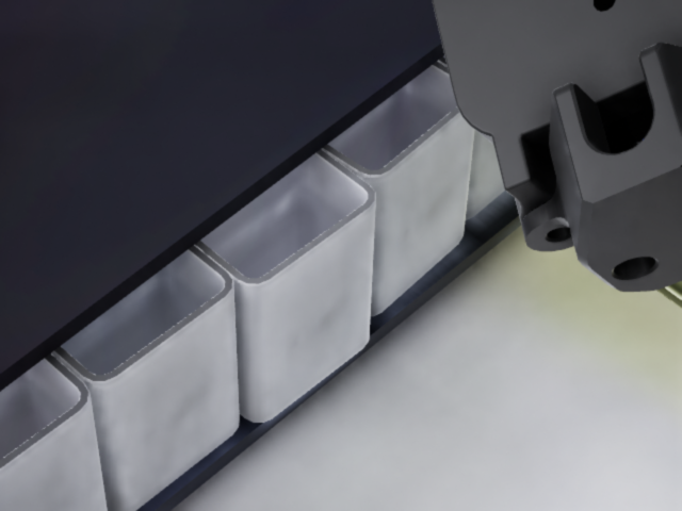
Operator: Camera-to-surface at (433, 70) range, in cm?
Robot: That's 39.0 cm.
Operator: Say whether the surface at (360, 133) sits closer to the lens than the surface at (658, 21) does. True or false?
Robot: False.
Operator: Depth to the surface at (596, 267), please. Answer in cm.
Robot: It's 23.3 cm away.
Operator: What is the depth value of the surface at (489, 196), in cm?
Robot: Approximately 42.3 cm.
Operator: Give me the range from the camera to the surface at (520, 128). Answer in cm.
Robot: The camera is 23.7 cm from the surface at (520, 128).
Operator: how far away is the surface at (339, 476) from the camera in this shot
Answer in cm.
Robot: About 38.3 cm from the camera.
